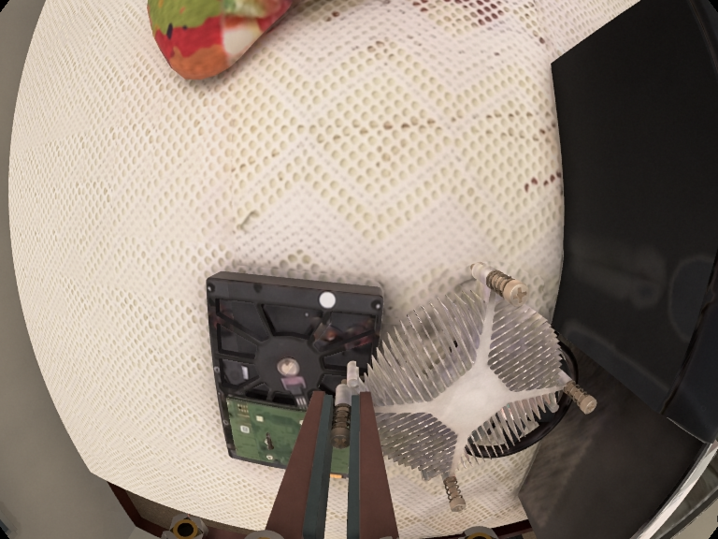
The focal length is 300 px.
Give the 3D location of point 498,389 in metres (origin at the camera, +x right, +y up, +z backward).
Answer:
(0.058, -0.050, -0.111)

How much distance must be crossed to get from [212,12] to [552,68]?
20.1 cm

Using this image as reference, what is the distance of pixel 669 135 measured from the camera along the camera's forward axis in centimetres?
6.6

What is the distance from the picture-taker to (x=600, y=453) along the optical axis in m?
0.126

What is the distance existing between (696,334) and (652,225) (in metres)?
0.050

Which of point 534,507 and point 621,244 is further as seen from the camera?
point 534,507

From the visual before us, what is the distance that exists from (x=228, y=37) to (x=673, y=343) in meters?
0.252

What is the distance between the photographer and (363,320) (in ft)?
0.539

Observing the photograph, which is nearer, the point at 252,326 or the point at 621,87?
the point at 621,87

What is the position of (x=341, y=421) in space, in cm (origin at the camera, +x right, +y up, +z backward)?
(-0.6, -5.4, -9.8)

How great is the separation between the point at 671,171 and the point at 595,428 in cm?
16.2

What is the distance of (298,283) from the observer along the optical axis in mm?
164

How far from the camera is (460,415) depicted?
0.113 m

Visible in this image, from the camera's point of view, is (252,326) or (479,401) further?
(252,326)

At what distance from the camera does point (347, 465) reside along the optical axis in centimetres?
18.1

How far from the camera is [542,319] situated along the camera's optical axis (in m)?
0.107

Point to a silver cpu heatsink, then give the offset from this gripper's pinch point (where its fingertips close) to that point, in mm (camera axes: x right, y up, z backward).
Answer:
[505, 327], offset (63, 34, 0)

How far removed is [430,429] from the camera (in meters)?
0.115
